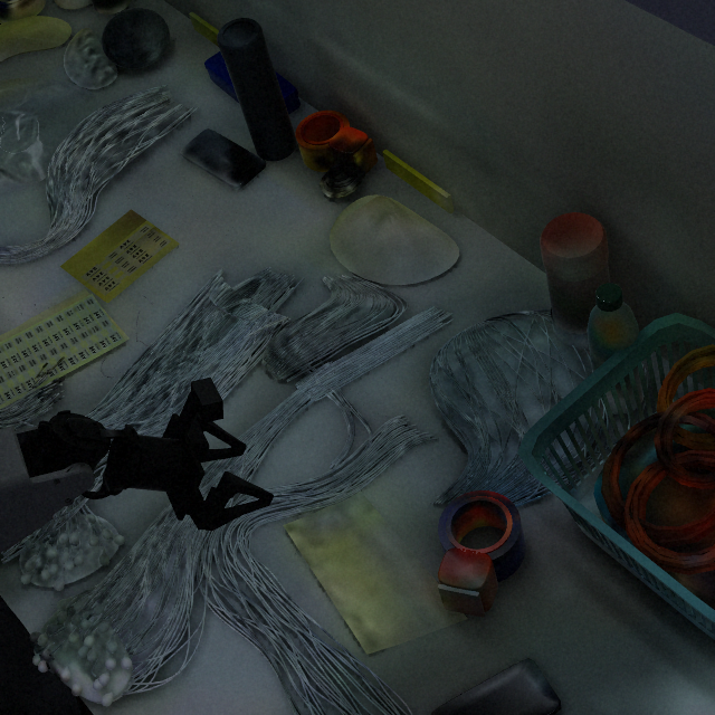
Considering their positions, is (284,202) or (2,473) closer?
(2,473)

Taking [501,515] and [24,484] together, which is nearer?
[24,484]

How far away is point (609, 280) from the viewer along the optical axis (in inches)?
74.88

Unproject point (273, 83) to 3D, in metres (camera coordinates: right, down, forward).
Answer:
(-0.125, -0.406, 2.237)

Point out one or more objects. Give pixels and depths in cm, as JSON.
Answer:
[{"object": "pale yellow rounded sheet", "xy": [390, 245], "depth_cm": 212.9}, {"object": "teal basket", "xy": [556, 422], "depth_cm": 178.1}]

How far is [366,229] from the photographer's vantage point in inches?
84.65

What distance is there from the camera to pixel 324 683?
5.807ft

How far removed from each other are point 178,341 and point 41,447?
0.564 meters

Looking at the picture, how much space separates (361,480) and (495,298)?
0.336 metres

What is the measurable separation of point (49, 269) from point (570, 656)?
1.022 meters

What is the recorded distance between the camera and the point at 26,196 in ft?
7.898

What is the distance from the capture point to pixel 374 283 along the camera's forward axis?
2.147m

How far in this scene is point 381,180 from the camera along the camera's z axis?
227.0 centimetres

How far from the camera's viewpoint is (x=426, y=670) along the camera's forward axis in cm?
176.3

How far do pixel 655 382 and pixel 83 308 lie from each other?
859 millimetres

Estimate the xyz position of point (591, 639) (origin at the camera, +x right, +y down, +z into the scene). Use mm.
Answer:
(270, 326, 1745)

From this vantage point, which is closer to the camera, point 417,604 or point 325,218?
point 417,604

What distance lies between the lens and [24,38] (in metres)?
2.623
